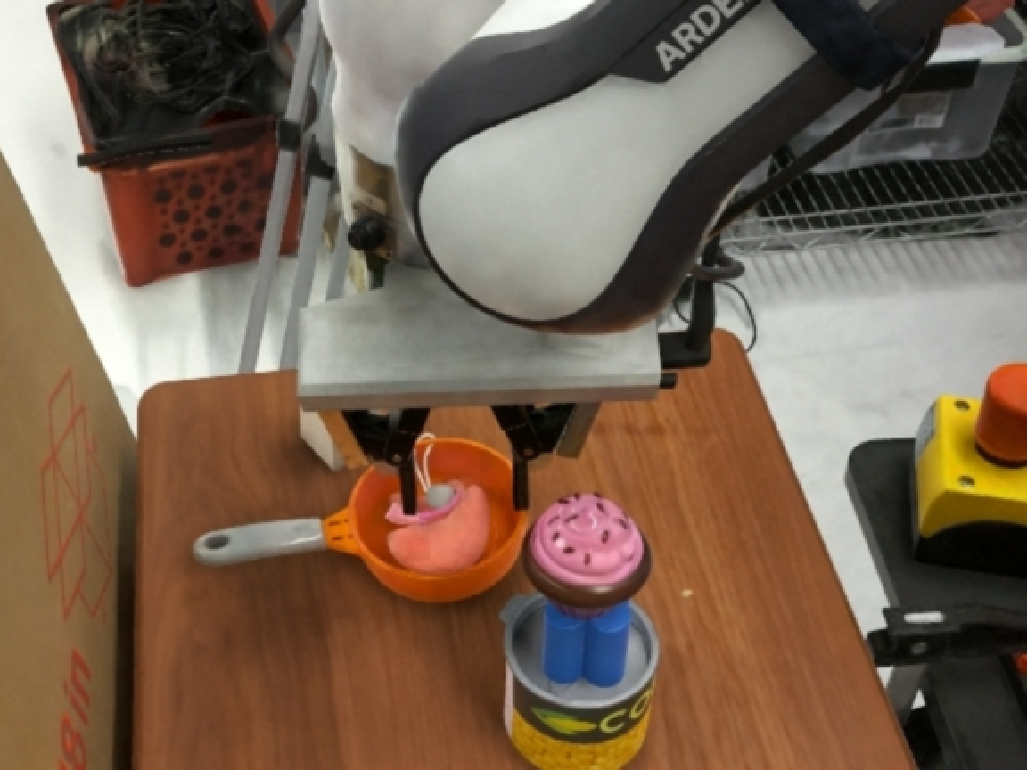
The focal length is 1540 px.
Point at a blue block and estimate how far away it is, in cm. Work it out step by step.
Position in the image: (566, 647)
Edges: (544, 643), (627, 643)
Apparent size = 627 - 544 = 83 px
Real size ≈ 3.4 cm
Depth = focal length · real size / apparent size = 1540 · 3.4 / 83 = 63.1 cm
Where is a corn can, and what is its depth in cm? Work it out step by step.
Position in the image: (558, 738)
Edges: (504, 714), (647, 724)
Apparent size = √((647 - 504)² + (724 - 714)²) = 143 px
Real size ≈ 6.3 cm
Depth = focal length · real size / apparent size = 1540 · 6.3 / 143 = 67.8 cm
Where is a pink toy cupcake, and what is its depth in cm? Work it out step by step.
Position in the image: (587, 565)
Edges: (543, 512), (629, 598)
Apparent size = √((629 - 543)² + (598 - 512)²) = 122 px
Real size ≈ 4.8 cm
Depth = focal length · real size / apparent size = 1540 · 4.8 / 122 = 60.6 cm
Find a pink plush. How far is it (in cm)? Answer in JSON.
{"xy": [453, 512], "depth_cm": 73.4}
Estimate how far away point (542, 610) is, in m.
0.69
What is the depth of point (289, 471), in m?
0.83
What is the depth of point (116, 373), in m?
2.00
